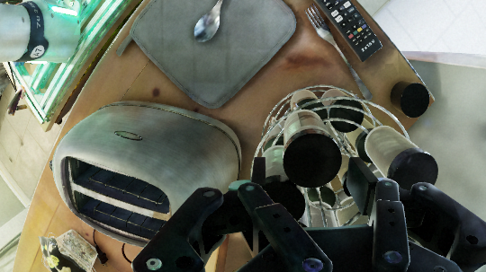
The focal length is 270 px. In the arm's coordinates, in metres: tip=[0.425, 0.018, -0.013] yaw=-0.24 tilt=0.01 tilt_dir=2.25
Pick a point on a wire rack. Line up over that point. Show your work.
Wire rack: pixel (345, 106)
Where the gripper would land: (303, 157)
Offset right in the image ≈ 0.055 m
Offset up in the image ≈ 0.020 m
Image right, in the arm's axes = (cos(yaw), sin(yaw)) = (cos(-0.24), sin(-0.24)) = (0.971, -0.238)
Image up, in the arm's axes = (-sin(yaw), cos(yaw)) = (0.238, 0.971)
Move = offset right × image right + offset up × image up = 0.055 × (0.971, -0.238) + 0.020 × (0.238, 0.971) = (0.058, 0.006) m
New position = tip + move = (0.425, 0.018) + (0.058, 0.006) = (0.483, 0.024) m
Length of the move = √(0.058² + 0.006²) = 0.058 m
Lined up before moving (within 0.02 m)? 0.058 ≥ 0.02, so no
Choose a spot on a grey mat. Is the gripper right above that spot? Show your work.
Grey mat: pixel (214, 74)
Where the gripper would land: (303, 157)
Offset right in the image ≈ -0.112 m
Offset up in the image ≈ 0.041 m
Image right, in the arm's axes = (cos(yaw), sin(yaw)) = (cos(-0.24), sin(-0.24)) = (0.971, -0.238)
Image up, in the arm's axes = (-sin(yaw), cos(yaw)) = (0.238, 0.971)
Move = offset right × image right + offset up × image up = -0.112 × (0.971, -0.238) + 0.041 × (0.238, 0.971) = (-0.099, 0.066) m
New position = tip + move = (0.425, 0.018) + (-0.099, 0.066) = (0.326, 0.084) m
Length of the move = √((-0.099)² + 0.066²) = 0.119 m
Lined up (within 0.02 m)? 0.119 ≥ 0.02, so no
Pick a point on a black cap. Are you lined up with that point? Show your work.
Black cap: pixel (406, 91)
Where the gripper would land: (303, 157)
Offset right in the image ≈ 0.186 m
Offset up in the image ≈ 0.024 m
Image right, in the arm's axes = (cos(yaw), sin(yaw)) = (cos(-0.24), sin(-0.24)) = (0.971, -0.238)
Image up, in the arm's axes = (-sin(yaw), cos(yaw)) = (0.238, 0.971)
Move = offset right × image right + offset up × image up = 0.186 × (0.971, -0.238) + 0.024 × (0.238, 0.971) = (0.186, -0.021) m
New position = tip + move = (0.425, 0.018) + (0.186, -0.021) = (0.611, -0.003) m
Length of the move = √(0.186² + (-0.021)²) = 0.187 m
Lined up (within 0.02 m)? 0.187 ≥ 0.02, so no
